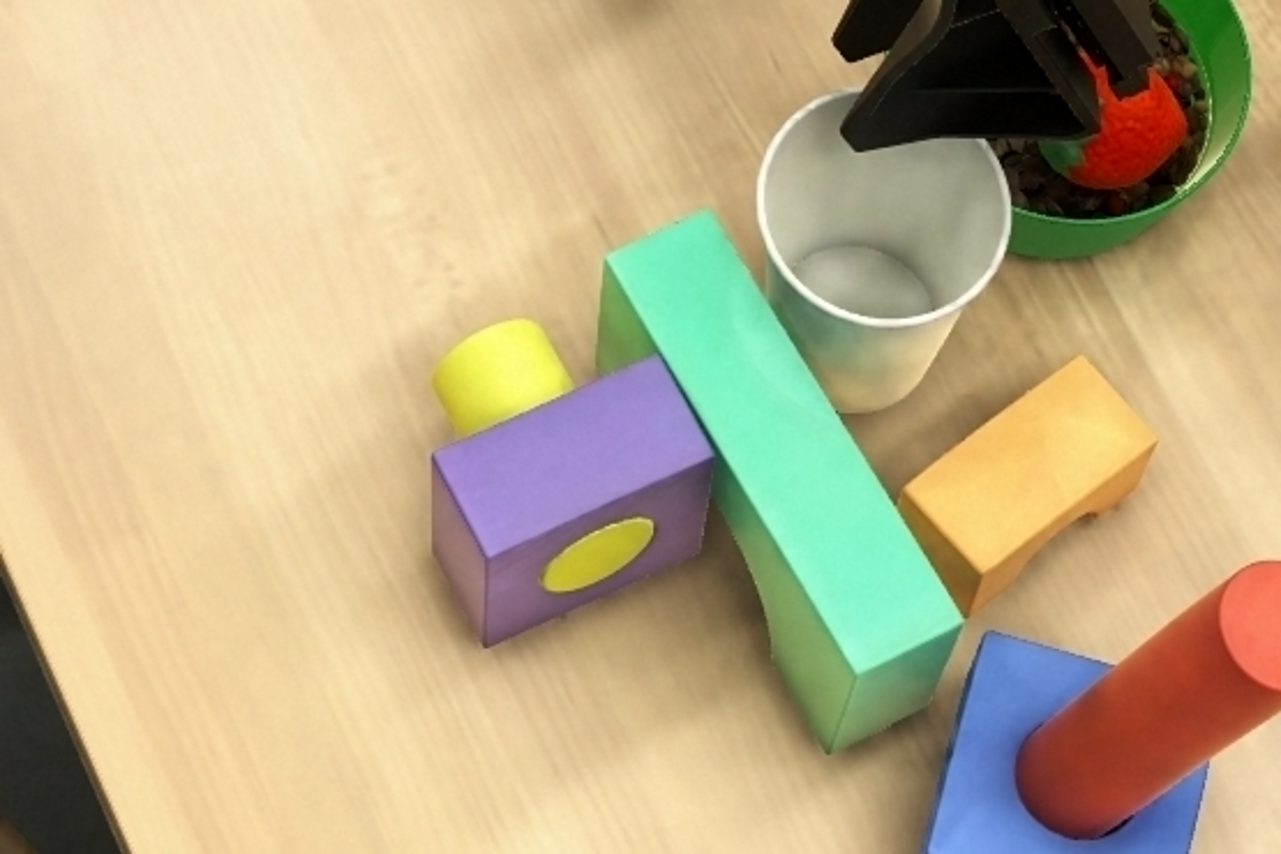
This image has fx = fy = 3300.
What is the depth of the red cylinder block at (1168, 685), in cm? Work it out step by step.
True size ≈ 3.7 cm
Edge pixels: (1140, 644), (1216, 754)
Size in the image = √((1216 − 1140)² + (754 − 644)²) = 134 px
Distance from the camera = focal length × true size / size in the image = 3300 × 3.7 / 134 = 91.1 cm
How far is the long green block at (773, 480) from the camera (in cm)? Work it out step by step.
True size ≈ 16.5 cm
Edge pixels: (633, 242), (911, 715)
Size in the image = √((911 − 633)² + (715 − 242)²) = 549 px
Distance from the camera = focal length × true size / size in the image = 3300 × 16.5 / 549 = 99.2 cm
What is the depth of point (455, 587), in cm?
101.5
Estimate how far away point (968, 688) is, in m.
0.995
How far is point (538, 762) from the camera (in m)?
1.008
